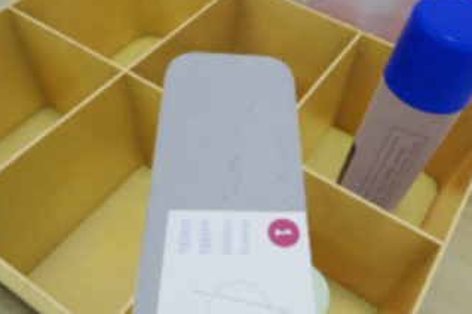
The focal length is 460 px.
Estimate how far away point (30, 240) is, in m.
0.238
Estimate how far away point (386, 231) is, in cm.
20.3
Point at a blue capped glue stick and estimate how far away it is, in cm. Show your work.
Pixel: (398, 138)
Edges: (357, 131), (427, 162)
Apparent size = sqrt((427 - 357)^2 + (162 - 131)^2) = 77 px
Physical size: about 3.5 cm
Depth = focal length * physical size / apparent size = 460 * 3.5 / 77 = 20.9 cm
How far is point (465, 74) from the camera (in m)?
0.174
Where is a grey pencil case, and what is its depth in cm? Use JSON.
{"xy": [224, 141], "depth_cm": 13.5}
